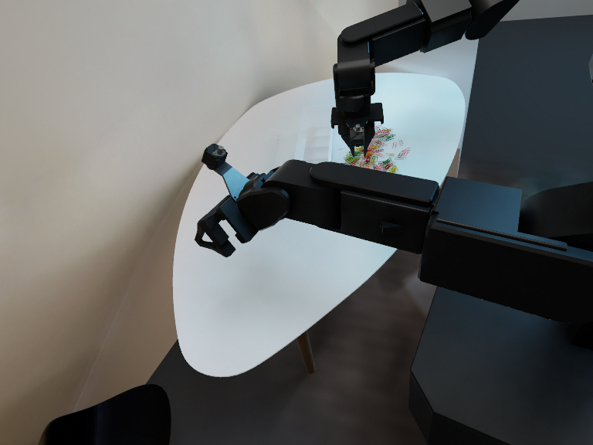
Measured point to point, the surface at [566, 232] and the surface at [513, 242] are 0.044m apart.
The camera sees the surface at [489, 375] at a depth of 0.715m.
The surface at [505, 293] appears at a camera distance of 0.360m.
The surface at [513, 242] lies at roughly 0.330m from the camera.
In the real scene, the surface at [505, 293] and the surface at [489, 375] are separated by 0.453m, point to point.
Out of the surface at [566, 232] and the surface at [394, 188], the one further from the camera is the surface at [394, 188].
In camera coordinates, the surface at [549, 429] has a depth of 0.635m.
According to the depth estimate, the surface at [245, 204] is 0.504m from the camera.
